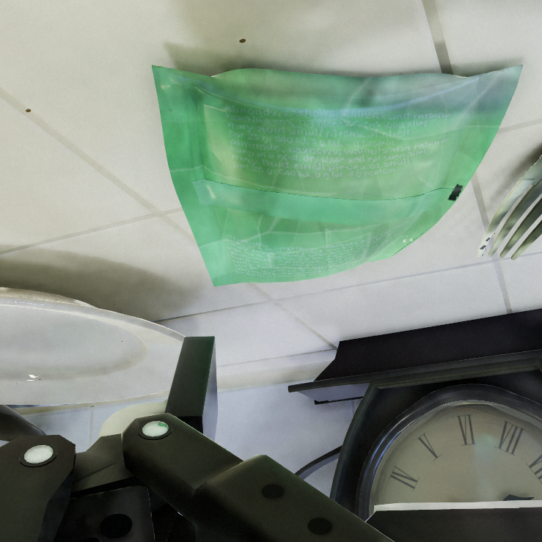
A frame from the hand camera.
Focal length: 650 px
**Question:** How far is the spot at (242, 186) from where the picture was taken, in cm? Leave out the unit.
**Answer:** 17.9

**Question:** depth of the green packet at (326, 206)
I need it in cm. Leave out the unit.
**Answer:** 18.3

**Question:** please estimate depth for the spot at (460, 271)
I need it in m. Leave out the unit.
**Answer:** 0.314

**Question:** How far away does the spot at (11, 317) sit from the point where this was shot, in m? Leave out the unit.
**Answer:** 0.324

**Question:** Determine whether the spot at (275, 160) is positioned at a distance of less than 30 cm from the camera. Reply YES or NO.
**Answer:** YES

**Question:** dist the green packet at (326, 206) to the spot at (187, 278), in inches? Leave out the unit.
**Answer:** 5.4

